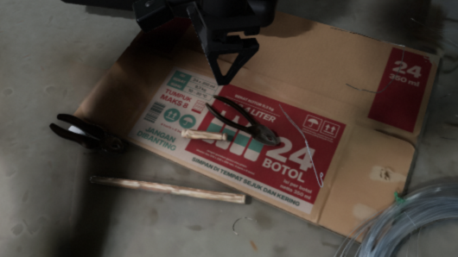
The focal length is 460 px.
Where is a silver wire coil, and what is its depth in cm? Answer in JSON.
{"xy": [430, 205], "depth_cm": 71.6}
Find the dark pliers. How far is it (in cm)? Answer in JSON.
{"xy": [263, 132], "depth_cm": 82.4}
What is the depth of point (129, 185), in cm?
79.0
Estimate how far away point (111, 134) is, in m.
0.869
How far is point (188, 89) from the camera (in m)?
0.913
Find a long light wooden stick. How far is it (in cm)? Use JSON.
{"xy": [227, 198], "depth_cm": 76.0}
